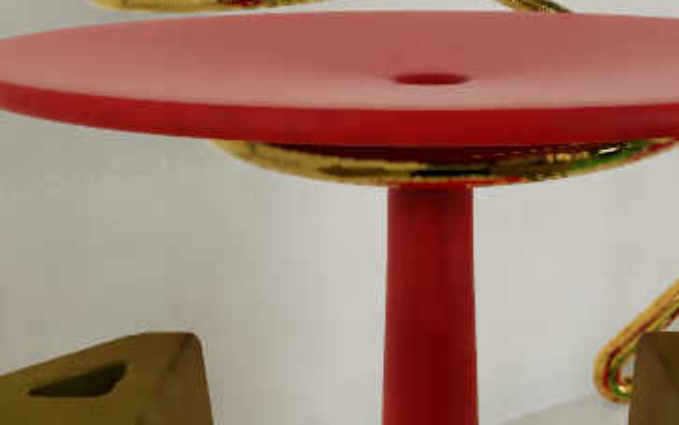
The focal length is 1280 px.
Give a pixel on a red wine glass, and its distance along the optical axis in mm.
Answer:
(476,77), 110 mm

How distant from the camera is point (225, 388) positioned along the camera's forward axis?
638 millimetres

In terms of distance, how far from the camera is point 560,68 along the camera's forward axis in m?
0.11

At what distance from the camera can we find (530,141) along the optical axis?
0.07 m

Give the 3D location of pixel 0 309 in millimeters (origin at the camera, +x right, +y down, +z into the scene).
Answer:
(-146, 42, 567)

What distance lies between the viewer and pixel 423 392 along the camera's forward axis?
0.11 m

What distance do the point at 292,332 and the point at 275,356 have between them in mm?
15

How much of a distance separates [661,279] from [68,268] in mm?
389

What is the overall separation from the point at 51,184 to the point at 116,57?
0.47 meters

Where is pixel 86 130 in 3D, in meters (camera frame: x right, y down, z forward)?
(-0.110, -0.036, 0.569)

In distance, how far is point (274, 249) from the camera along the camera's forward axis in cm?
63.5

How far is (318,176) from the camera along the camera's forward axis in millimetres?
105

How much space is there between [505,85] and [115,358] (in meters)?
0.04

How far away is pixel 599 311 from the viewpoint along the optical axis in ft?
2.53

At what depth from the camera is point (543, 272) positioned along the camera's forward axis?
2.425 feet
